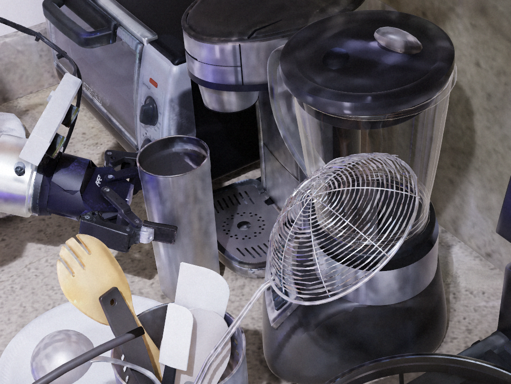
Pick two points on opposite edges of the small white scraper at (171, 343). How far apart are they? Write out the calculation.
Actual size ≈ 2.8 cm
Endpoints: (161, 342), (190, 346)
Size in the image = √((190 - 161)² + (346 - 342)²) = 29 px
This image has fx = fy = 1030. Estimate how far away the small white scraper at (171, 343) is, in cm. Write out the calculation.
Distance from the camera = focal length · actual size / size in the image = 1030 · 2.8 / 29 = 99.4 cm
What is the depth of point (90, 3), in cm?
138.4
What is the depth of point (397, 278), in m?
1.029
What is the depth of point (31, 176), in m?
1.134
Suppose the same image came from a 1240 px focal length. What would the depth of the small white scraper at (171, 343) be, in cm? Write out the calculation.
Distance from the camera = focal length · actual size / size in the image = 1240 · 2.8 / 29 = 119.7 cm
